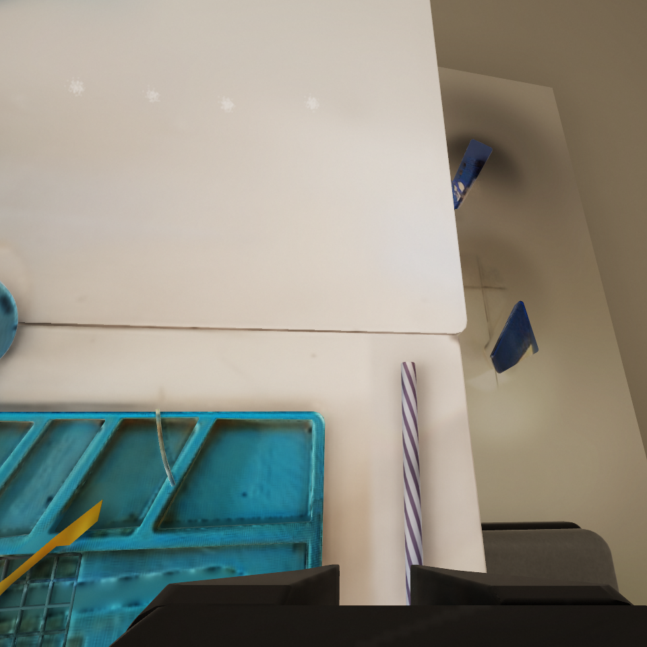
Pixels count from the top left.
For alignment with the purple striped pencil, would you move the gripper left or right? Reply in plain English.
I'm going with right.
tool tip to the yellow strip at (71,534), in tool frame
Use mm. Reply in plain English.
Should be 108 millimeters left, 7 millimeters up and 22 millimeters forward.
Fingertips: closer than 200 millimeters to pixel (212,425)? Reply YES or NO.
YES
